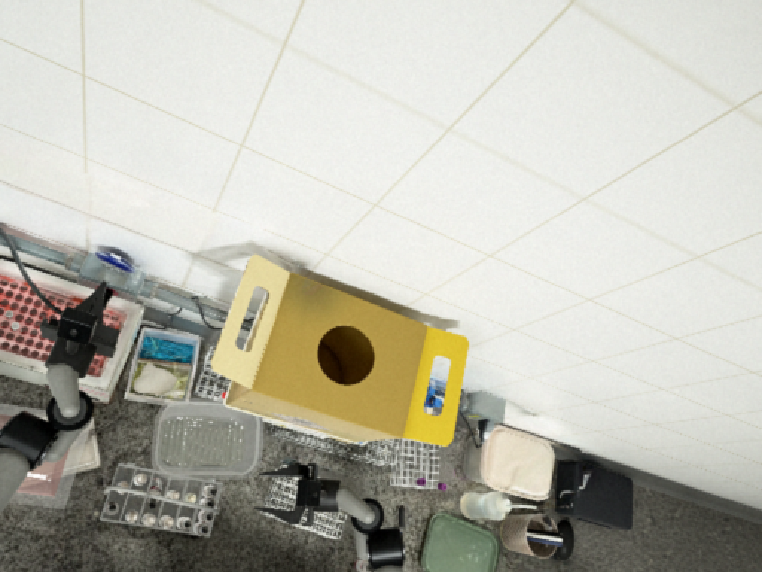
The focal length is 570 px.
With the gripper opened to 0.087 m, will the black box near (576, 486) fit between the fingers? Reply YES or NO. NO
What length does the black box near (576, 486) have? 0.2 m or so.
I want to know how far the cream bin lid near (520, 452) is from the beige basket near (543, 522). That's roughly 0.2 m.
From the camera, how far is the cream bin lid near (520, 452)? About 1.4 m from the camera.
